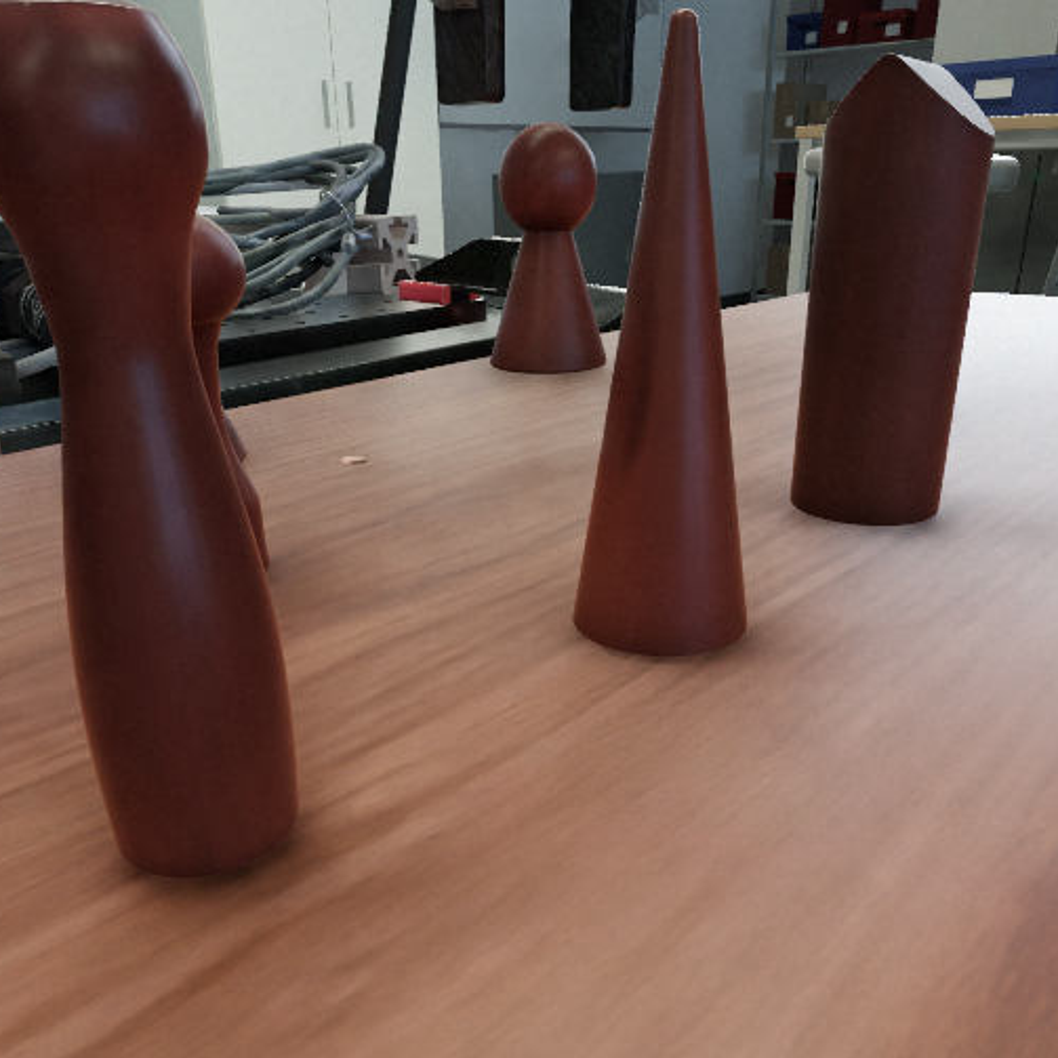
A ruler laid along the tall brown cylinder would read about 0.07 metres.
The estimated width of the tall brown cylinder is 0.03 metres.
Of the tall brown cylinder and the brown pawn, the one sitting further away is the brown pawn.
